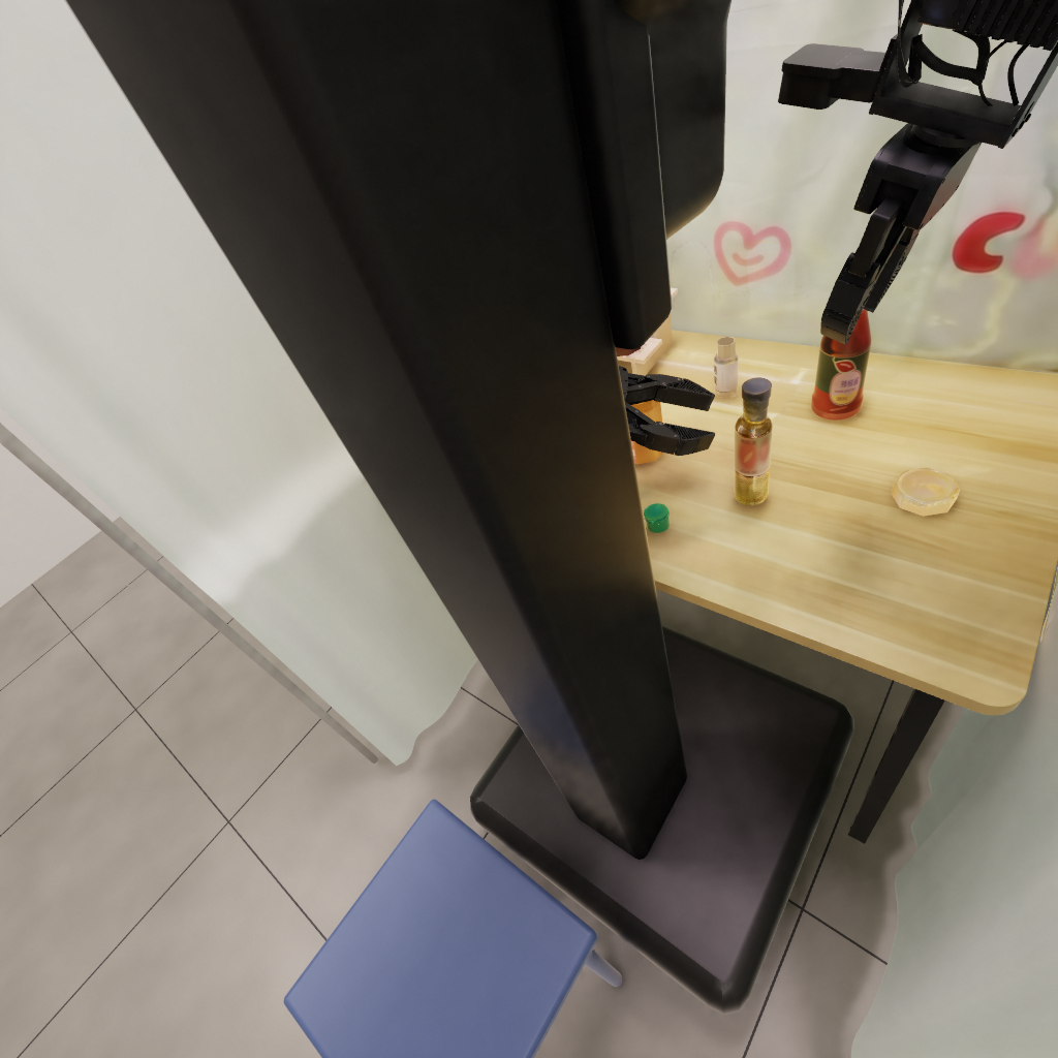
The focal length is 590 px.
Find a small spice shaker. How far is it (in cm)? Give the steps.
Position in the image: (727, 390)
Opposite edges: (726, 336), (726, 398)
Span in pixels = 398 − 336 = 62 px
True span ≈ 9.8 cm
Depth = focal length × true span / span in pixels = 590 × 9.8 / 62 = 93.3 cm
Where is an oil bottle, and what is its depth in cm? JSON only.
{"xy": [752, 470], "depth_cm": 75.4}
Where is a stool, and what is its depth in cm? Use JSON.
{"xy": [434, 966], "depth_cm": 78.7}
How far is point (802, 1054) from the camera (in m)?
0.962
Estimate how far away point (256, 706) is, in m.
1.722
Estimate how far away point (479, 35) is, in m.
0.270
